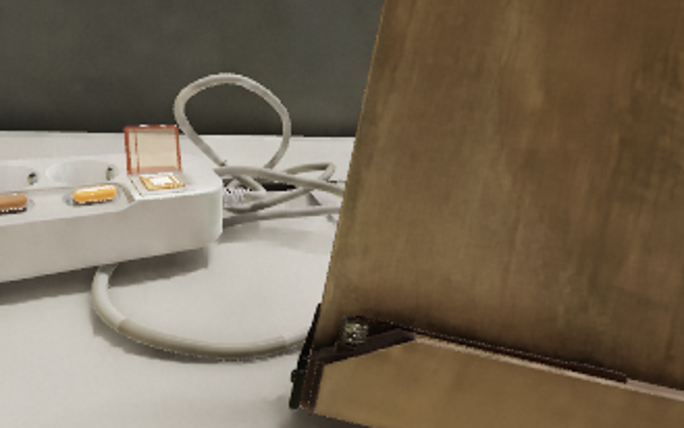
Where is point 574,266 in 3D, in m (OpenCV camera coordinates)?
(0.091, 0.021, 0.199)

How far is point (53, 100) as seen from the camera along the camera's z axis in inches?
18.14

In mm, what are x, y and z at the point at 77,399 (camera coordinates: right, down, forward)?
(-108, 74, 184)

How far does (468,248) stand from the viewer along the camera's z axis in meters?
0.20

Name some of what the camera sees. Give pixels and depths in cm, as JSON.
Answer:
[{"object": "white power cable", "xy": [250, 183], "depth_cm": 37.7}]

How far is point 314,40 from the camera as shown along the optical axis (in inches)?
23.06

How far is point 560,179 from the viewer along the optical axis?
0.20 m

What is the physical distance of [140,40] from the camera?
48.0cm

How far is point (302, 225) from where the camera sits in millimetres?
373

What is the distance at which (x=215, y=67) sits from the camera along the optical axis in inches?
21.03

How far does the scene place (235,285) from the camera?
27.9 centimetres
